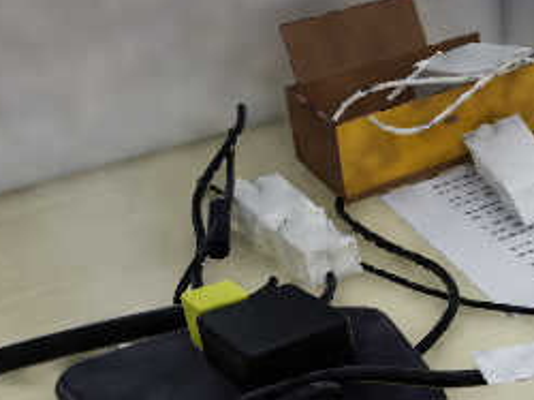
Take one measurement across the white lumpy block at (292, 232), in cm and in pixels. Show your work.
Physical size: about 3.9 cm
Endpoints: (272, 258), (314, 205)
Size in pixels = sqrt((314 - 272)^2 + (258 - 205)^2) = 68 px
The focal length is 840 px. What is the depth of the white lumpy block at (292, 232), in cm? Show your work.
Distance = focal length * physical size / size in pixels = 840 * 3.9 / 68 = 48.2 cm
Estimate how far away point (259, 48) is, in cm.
65.0
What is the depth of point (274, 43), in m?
0.65
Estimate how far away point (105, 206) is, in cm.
57.6
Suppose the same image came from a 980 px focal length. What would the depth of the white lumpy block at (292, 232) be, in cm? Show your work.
Distance = focal length * physical size / size in pixels = 980 * 3.9 / 68 = 56.2 cm
